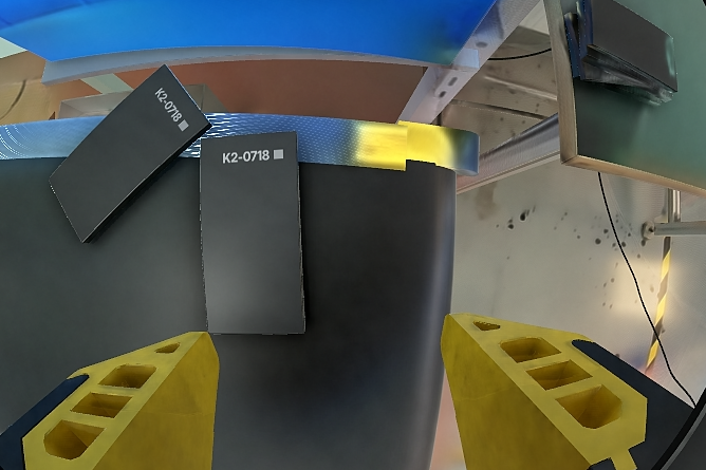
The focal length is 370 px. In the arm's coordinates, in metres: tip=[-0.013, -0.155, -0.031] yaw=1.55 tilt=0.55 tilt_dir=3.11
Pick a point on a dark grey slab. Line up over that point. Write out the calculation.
Dark grey slab: at (606, 77)
Going straight down, the gripper lands at: (328, 300)
Gap right in the picture ≈ 0.188 m
Gap up in the picture ≈ 0.117 m
Picture right, in the arm's axes = (cos(yaw), sin(yaw)) = (cos(1.55), sin(1.55)) = (0.021, 1.000)
Picture up, in the arm's axes = (-sin(yaw), cos(yaw)) = (-1.000, 0.021)
Move = gap right · picture right + gap up · picture up = 0.188 · (0.021, 1.000) + 0.117 · (-1.000, 0.021) = (-0.113, 0.190) m
Goal = tip + move = (-0.013, -0.155) + (-0.113, 0.190) = (-0.126, 0.035) m
Length of the move = √((-0.113)² + 0.190²) = 0.221 m
Lined up already (within 0.02 m)? 0.221 ≥ 0.02, so no
